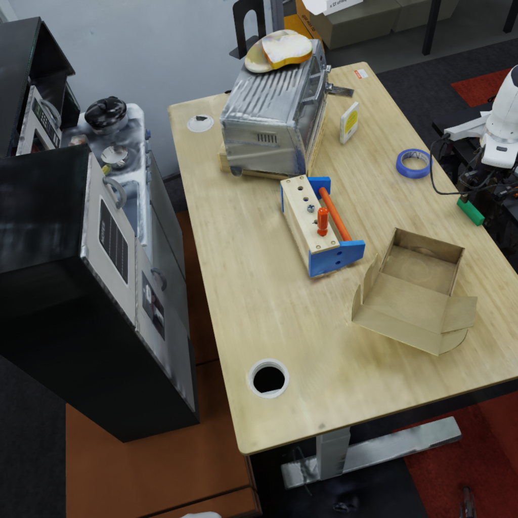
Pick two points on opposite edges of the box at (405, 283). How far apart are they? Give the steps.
True span ≈ 23.1 cm
Edges: (367, 269), (475, 311)
Span in pixels = √((475 - 367)² + (311 - 269)²) = 116 px
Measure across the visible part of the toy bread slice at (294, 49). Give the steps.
True span ≈ 13.3 cm
Edges: (264, 54), (312, 47)
Span in pixels = √((312 - 264)² + (54 - 47)²) = 49 px
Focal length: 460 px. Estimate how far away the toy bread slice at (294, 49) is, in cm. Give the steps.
Distance from the camera = focal length · true span / span in pixels = 460 · 13.3 / 49 = 124.9 cm
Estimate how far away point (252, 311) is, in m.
1.132
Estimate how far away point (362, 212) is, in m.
1.285
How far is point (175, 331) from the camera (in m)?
1.459
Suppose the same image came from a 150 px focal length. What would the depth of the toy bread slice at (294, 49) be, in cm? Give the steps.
Distance from the camera = focal length · true span / span in pixels = 150 · 13.3 / 49 = 40.7 cm
